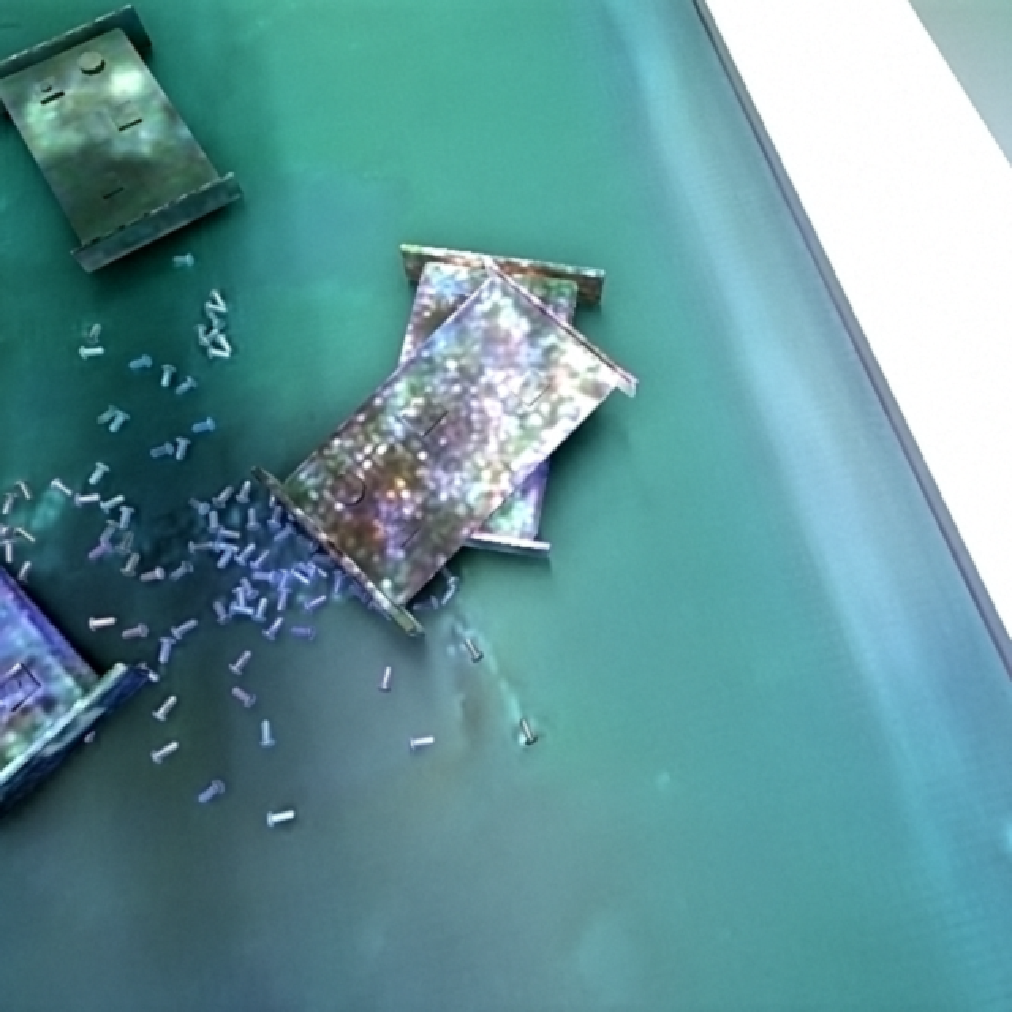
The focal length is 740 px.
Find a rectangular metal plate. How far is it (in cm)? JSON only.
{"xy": [57, 100], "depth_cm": 18.1}
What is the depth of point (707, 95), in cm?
18.7
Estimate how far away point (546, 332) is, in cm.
14.3
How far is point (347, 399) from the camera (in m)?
0.161
